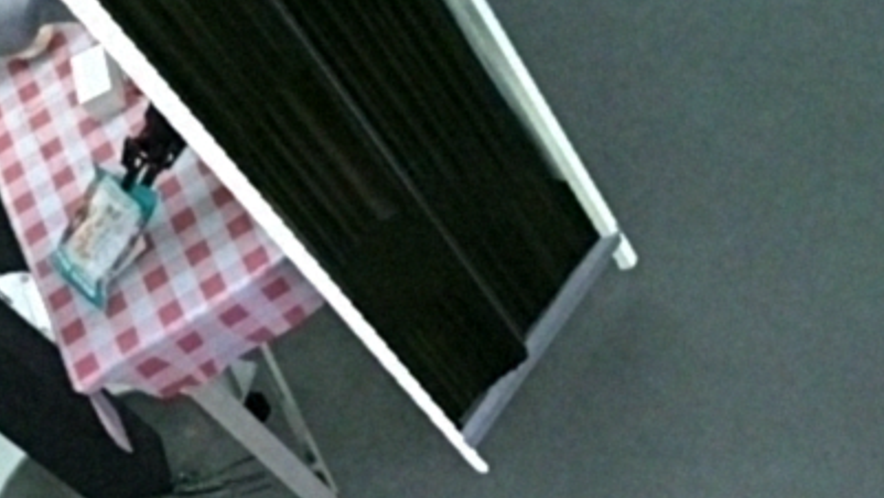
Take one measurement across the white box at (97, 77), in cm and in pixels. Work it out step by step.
Real span ~ 13.0 cm
Edge pixels: (91, 48), (105, 116)
Apparent span = sqrt((105 - 91)**2 + (116 - 48)**2) = 69 px
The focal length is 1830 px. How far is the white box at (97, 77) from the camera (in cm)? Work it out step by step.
Distance = focal length * real span / apparent span = 1830 * 13.0 / 69 = 344.8 cm
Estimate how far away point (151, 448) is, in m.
3.652
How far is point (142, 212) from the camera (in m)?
2.987
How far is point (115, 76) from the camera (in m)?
3.255
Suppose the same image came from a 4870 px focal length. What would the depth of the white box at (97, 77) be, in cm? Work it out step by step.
Distance = focal length * real span / apparent span = 4870 * 13.0 / 69 = 917.5 cm
